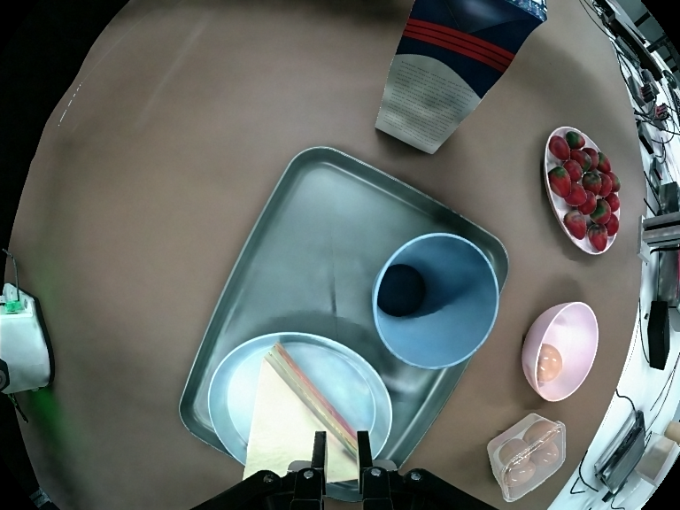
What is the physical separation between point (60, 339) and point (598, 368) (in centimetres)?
84.0

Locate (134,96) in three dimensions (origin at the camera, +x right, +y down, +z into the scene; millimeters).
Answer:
(-299, -231, 266)

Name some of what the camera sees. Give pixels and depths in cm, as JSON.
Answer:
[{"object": "pink bowl", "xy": [575, 334], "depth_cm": 24.8}, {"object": "blue cup", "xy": [418, 294], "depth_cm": 25.4}, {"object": "egg box lid", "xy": [527, 478], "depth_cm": 18.9}, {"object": "milk carton", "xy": [447, 78], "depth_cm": 15.6}]

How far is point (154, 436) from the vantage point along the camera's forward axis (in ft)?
0.798

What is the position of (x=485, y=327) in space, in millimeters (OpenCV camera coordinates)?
(93, 46, 152)

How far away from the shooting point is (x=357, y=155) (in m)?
0.269

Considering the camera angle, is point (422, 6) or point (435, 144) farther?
point (435, 144)

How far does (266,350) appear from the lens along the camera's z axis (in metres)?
0.244

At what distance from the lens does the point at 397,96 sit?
20.7 cm

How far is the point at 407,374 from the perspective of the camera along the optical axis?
254 millimetres

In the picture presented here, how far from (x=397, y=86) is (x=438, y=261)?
0.149 meters

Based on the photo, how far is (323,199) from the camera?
0.860 feet

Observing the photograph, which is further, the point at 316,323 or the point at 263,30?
the point at 263,30

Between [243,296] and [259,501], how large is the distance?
19.1 cm

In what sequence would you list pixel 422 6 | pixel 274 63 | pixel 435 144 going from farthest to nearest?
1. pixel 274 63
2. pixel 435 144
3. pixel 422 6

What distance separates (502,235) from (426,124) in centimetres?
14.9

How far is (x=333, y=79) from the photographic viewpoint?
274 mm

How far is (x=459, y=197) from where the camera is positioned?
269 millimetres
